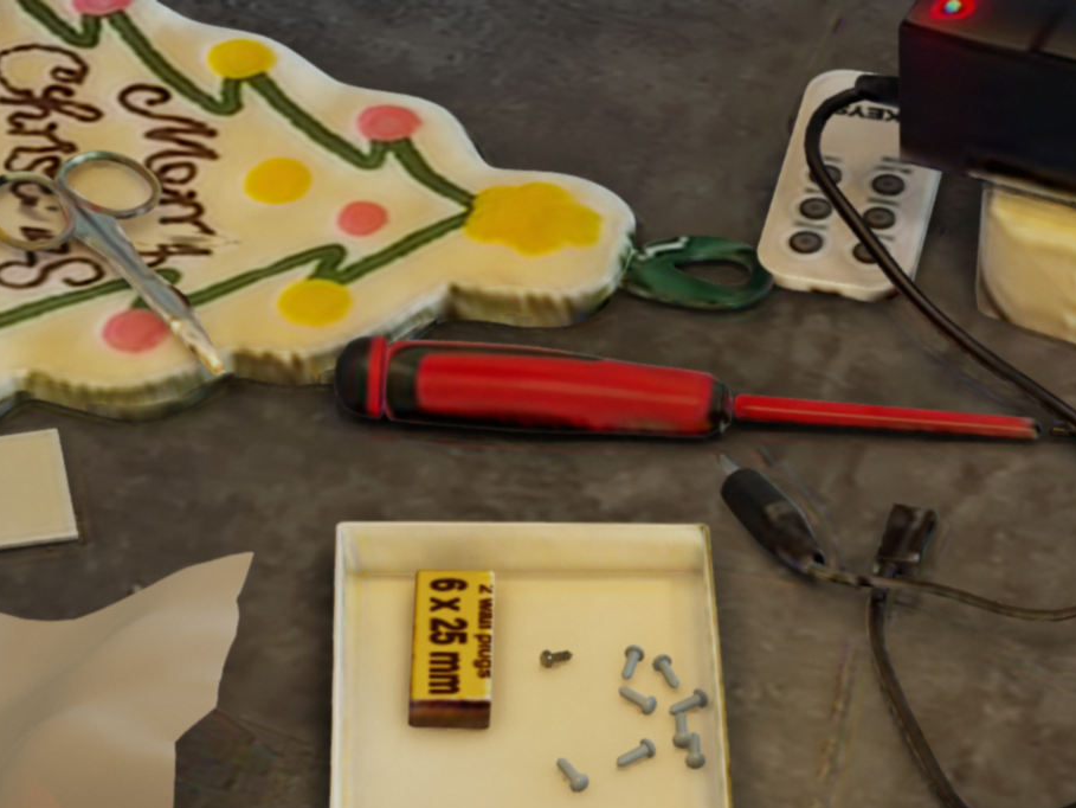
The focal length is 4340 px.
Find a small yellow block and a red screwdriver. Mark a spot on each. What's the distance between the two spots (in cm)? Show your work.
Small yellow block: at (448, 613), depth ≈ 92.8 cm
Red screwdriver: at (701, 410), depth ≈ 97.6 cm
Gap across the image ≈ 7.1 cm
Depth gap = 97.6 − 92.8 = 4.8 cm
Straight-line distance = √(gap across the image² + depth gap²) = √(7.1² + 4.8²) = 8.6 cm
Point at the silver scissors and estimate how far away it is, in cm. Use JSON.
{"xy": [92, 219], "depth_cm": 101.7}
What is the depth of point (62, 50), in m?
1.068
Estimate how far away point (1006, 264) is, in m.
1.008
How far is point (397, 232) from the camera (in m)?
1.017
